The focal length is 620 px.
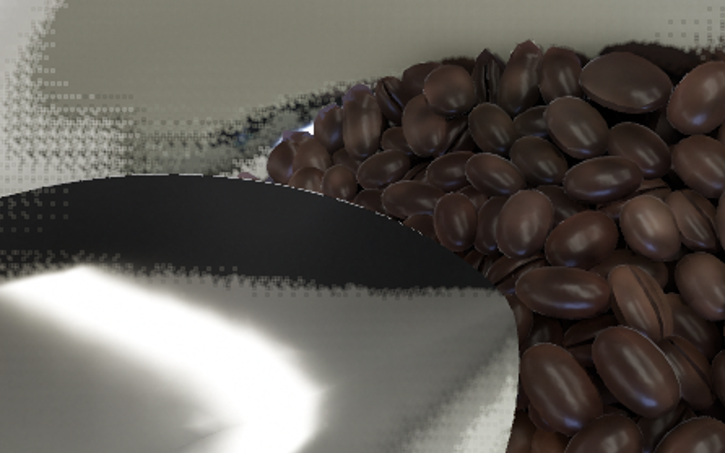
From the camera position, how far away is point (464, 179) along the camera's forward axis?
10.6 centimetres

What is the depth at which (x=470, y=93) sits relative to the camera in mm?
108

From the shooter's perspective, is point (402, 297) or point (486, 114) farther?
point (486, 114)

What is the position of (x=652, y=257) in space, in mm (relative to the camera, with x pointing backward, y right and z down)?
(-86, 39, 4)

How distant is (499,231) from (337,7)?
5.0cm

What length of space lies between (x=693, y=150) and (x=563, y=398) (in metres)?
0.039

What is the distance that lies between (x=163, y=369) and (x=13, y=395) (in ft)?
0.058

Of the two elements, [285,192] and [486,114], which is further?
[486,114]

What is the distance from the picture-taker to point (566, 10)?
9.7 centimetres

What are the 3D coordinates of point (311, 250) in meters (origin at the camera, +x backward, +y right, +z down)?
(-0.078, -0.006, 0.003)

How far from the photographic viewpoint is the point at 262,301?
3.10 inches

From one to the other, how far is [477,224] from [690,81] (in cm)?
3.6

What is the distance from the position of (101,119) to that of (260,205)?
56mm

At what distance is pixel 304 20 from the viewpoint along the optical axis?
0.370 ft

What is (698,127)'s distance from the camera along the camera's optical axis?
0.087 m

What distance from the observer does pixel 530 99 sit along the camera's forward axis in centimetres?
10.4

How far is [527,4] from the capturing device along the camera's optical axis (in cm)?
10.0

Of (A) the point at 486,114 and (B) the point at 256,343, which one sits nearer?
(B) the point at 256,343

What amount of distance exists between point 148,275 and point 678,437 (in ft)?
0.218

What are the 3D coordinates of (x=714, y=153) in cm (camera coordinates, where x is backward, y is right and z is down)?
(-8.6, 4.7, -1.0)

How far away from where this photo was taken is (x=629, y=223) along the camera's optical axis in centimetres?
8.6
